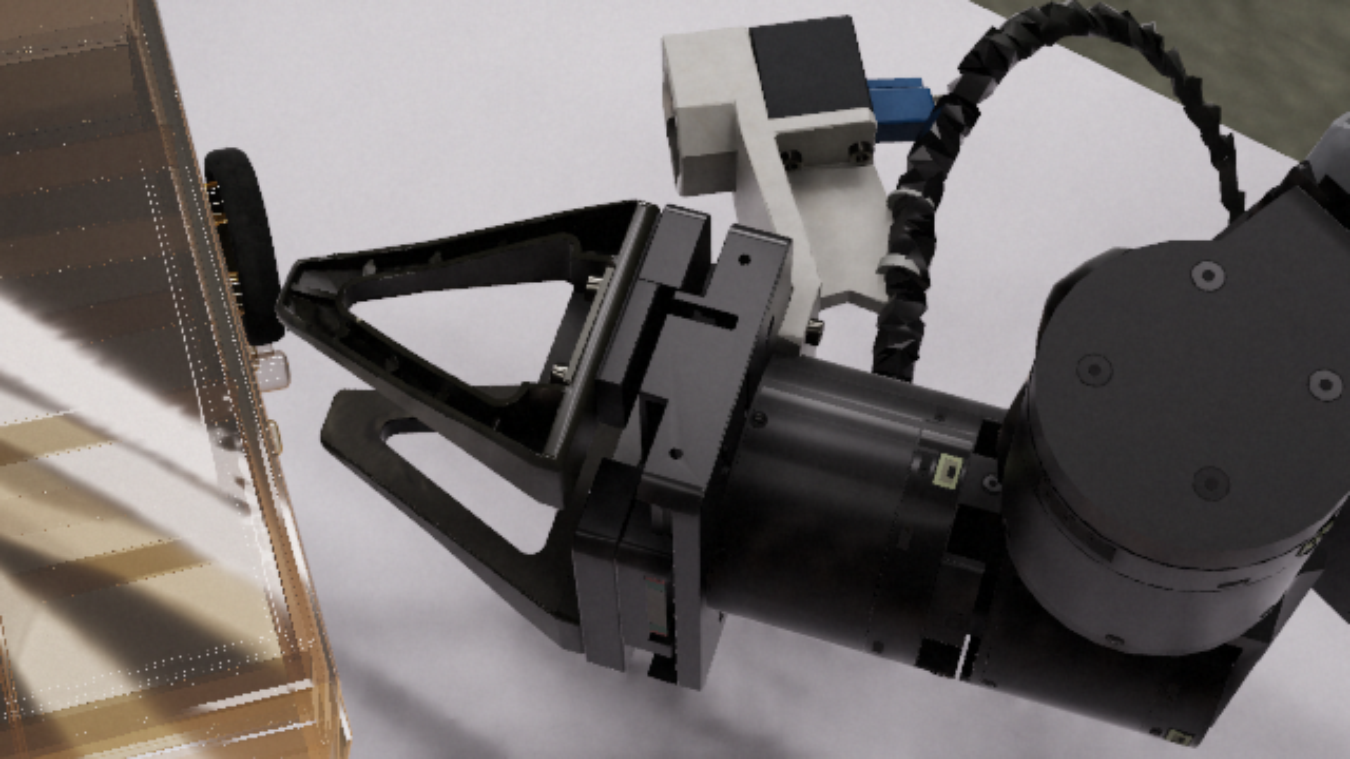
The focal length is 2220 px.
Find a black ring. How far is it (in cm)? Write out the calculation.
Pixel: (264, 292)
Opposite edges: (223, 147), (274, 342)
Span in the image = sqrt((274 - 223)^2 + (342 - 147)^2) = 202 px
True span: about 4.5 cm
Depth = focal length * true span / span in the image = 2220 * 4.5 / 202 = 49.5 cm
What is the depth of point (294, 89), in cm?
63.9
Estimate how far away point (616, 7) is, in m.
0.67
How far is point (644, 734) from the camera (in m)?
0.55
